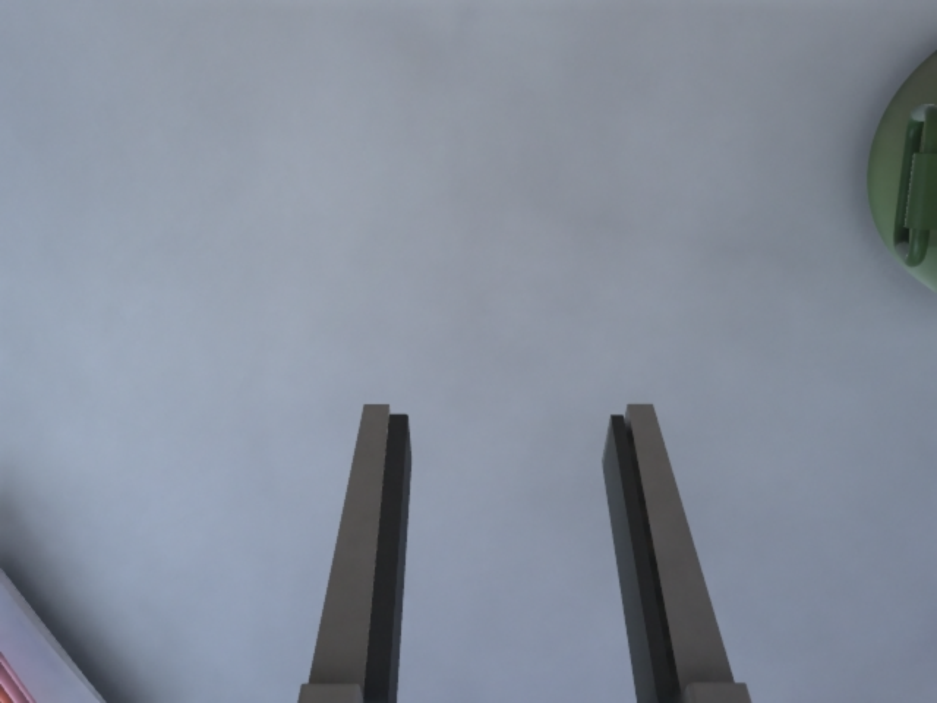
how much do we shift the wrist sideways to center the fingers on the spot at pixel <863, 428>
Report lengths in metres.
0.11 m to the right
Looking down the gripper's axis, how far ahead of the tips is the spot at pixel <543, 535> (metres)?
~0.07 m
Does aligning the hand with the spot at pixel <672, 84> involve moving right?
yes
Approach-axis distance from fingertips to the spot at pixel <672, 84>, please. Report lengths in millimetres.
~131 mm
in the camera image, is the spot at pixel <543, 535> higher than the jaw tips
no
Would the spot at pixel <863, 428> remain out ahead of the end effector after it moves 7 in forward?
no
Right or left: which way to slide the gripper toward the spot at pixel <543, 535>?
right
